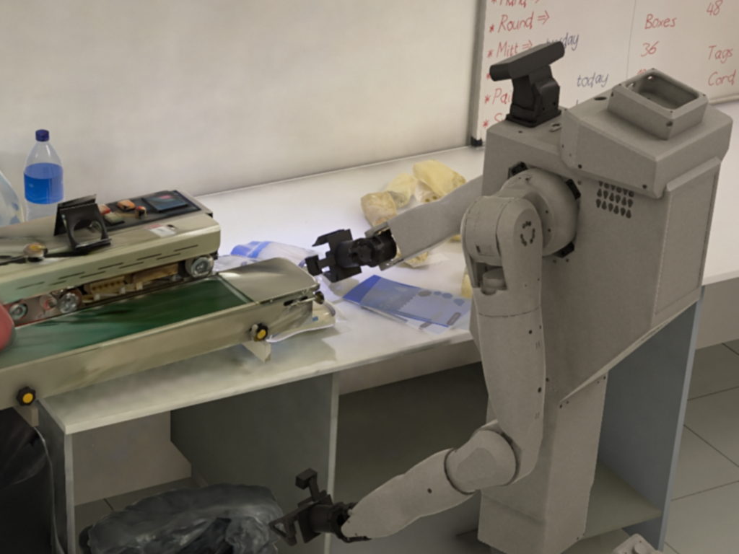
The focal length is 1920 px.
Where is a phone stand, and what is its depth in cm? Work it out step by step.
Position in the image: (78, 210)
Endpoints: (73, 199), (85, 250)
Span in the image = √((85 - 73)² + (250 - 199)²) = 52 px
True span ≈ 11.0 cm
Distance = focal length × true span / span in the image = 1920 × 11.0 / 52 = 406.2 cm
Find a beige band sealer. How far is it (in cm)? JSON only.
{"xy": [167, 239], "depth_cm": 389.3}
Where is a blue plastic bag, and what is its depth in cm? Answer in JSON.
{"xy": [408, 296], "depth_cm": 425.1}
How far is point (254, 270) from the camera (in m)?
4.02
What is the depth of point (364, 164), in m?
4.89
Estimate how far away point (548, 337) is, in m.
3.56
